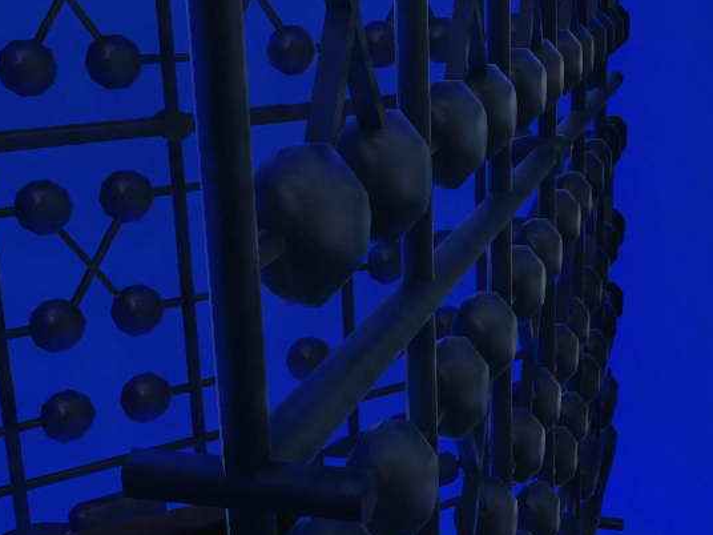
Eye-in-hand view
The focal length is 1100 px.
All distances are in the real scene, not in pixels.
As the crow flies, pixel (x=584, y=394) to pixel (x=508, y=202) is 84 mm.
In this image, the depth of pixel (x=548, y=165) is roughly 130 mm.
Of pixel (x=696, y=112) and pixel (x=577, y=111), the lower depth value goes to pixel (x=577, y=111).
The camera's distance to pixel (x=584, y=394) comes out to 184 mm.
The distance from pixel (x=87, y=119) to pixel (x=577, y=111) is 80 mm.
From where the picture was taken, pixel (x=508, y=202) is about 108 mm away.
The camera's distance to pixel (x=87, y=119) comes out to 184 mm.
